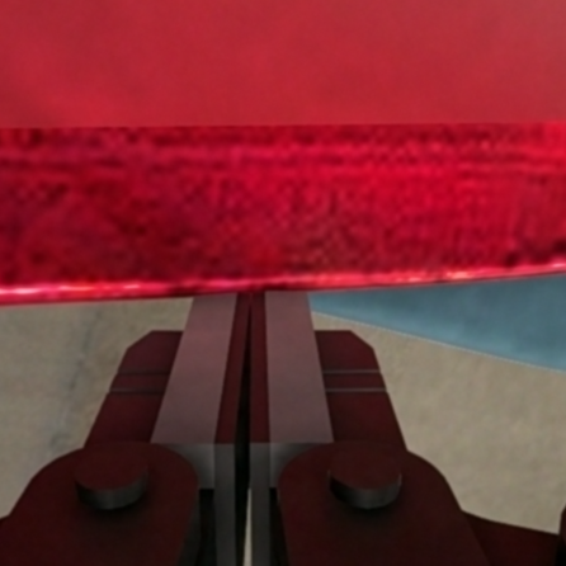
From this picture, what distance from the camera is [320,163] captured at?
0.302ft

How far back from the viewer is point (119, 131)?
0.083 metres

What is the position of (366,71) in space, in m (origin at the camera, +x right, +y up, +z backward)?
(0.010, 0.025, -0.090)

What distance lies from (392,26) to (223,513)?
0.057 m

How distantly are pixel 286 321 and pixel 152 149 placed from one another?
2.4 cm

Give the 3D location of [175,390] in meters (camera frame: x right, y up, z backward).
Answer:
(-0.010, -0.010, -0.071)

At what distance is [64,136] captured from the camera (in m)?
0.081

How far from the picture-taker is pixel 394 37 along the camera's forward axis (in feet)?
0.297

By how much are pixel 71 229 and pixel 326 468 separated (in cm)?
4.2

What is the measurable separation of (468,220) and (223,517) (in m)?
0.053

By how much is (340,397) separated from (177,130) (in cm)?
3.3

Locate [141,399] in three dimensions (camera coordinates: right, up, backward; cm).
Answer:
(-1.4, -1.1, -7.8)

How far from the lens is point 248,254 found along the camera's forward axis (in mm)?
92

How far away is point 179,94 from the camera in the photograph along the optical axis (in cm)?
8.4

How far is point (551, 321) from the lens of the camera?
0.525 feet

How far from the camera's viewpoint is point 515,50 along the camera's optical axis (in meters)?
0.096

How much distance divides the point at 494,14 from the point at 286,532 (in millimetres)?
69

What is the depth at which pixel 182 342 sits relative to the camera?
0.264 ft
